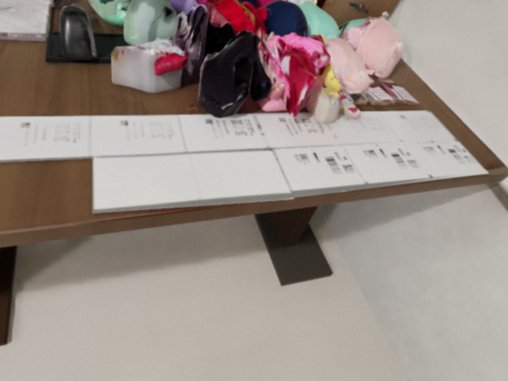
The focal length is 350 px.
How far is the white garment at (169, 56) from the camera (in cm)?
70.4
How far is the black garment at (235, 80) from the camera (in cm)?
63.6
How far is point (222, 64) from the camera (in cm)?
64.1
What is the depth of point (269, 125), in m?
0.68
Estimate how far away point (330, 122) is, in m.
0.72
